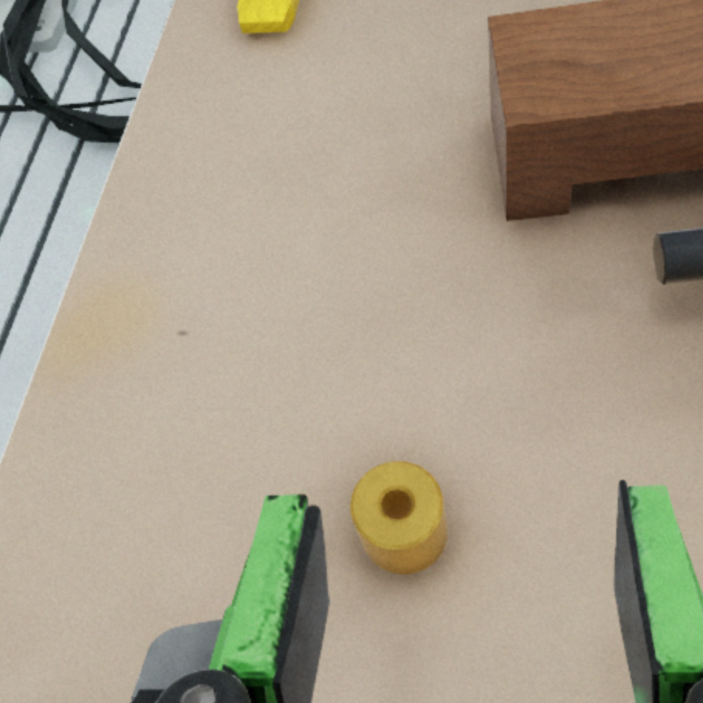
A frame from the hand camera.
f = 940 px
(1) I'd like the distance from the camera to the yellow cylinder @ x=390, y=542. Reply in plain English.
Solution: About 256 millimetres.
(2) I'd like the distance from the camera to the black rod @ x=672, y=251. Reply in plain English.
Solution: About 273 millimetres.
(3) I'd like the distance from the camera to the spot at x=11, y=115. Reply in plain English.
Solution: About 602 millimetres.
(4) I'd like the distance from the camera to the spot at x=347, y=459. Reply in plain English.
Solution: About 297 millimetres.
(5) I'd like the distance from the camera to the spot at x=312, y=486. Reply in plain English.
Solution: About 294 millimetres.
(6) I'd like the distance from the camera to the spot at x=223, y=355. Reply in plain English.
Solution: About 323 millimetres.
